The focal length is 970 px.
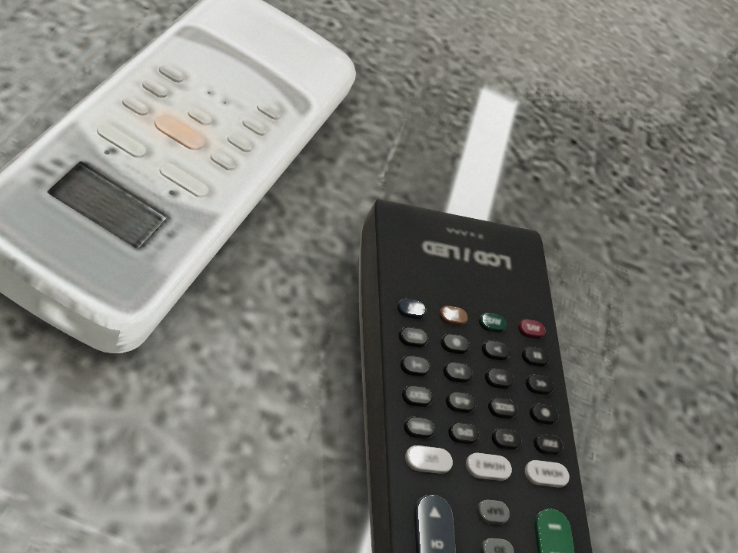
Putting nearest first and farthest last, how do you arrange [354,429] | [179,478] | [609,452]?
1. [179,478]
2. [354,429]
3. [609,452]

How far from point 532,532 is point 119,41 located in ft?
0.615

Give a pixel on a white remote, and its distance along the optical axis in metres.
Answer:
[168,187], 0.247 metres

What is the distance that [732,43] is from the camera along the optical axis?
0.428 m

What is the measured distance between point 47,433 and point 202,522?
0.040m

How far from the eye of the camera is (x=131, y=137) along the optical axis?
0.252 meters

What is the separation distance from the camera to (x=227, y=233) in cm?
25.0

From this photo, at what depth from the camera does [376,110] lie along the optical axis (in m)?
0.320

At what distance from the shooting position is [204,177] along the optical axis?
254 millimetres

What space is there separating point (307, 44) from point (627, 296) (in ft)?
0.422

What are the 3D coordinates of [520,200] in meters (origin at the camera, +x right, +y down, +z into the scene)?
(0.049, -0.025, 0.319)

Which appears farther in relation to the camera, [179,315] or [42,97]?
[42,97]

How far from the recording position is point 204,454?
0.228 meters

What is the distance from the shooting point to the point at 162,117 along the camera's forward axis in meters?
0.260

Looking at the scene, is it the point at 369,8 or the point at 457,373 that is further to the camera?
the point at 369,8

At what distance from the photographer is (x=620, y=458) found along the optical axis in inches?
10.70

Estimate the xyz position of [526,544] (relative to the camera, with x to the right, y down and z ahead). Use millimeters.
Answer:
(36, 60, 220)

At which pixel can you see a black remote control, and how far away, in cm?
[457,281], 25.4 cm

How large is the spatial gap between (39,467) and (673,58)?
1.002 ft
